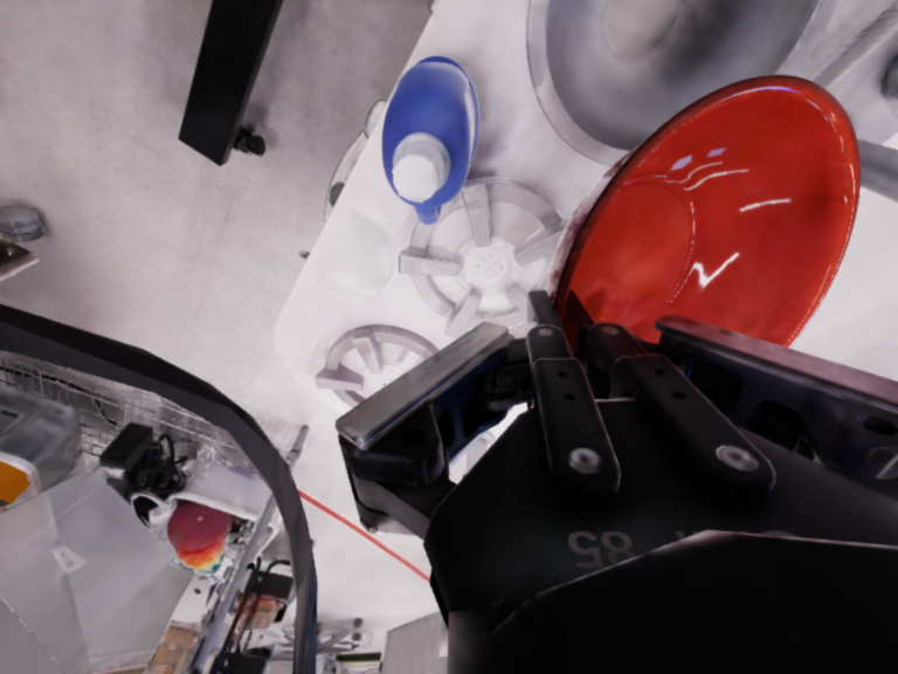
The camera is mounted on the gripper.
[INFO] the blue bottle at (454,121) lateral side vs the fingertips: left
[INFO] the blue bottle at (454,121) along-axis distance ahead of gripper: 0.046 m
[INFO] the blue bottle at (454,121) vert. offset from the gripper's centerline, wrist cam: 0.072 m up
